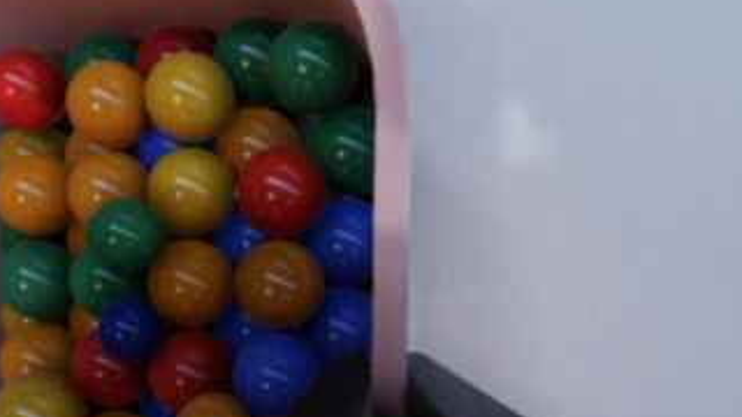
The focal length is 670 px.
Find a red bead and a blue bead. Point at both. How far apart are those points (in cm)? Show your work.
Red bead: at (26, 98), depth ≈ 14.1 cm
Blue bead: at (137, 320), depth ≈ 12.6 cm
Gap across the image ≈ 5.5 cm
Depth gap = 14.1 - 12.6 = 1.5 cm
Total distance = sqrt(gap across the image^2 + depth gap^2) = sqrt(5.5^2 + 1.5^2) = 5.7 cm
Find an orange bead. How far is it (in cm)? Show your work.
Pixel: (112, 123)
Opposite edges: (99, 61), (116, 148)
Size in pixels = sqrt((116 - 99)^2 + (148 - 61)^2) = 89 px
True size ≈ 1.7 cm
Distance from the camera = focal length * true size / size in pixels = 670 * 1.7 / 89 = 12.8 cm
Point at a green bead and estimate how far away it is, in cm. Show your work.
Pixel: (24, 293)
Opposite edges: (35, 241), (35, 319)
Size in pixels = 319 - 241 = 78 px
True size ≈ 1.7 cm
Distance from the camera = focal length * true size / size in pixels = 670 * 1.7 / 78 = 14.6 cm
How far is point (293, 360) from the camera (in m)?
0.124
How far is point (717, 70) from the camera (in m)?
0.145
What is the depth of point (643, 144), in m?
0.152
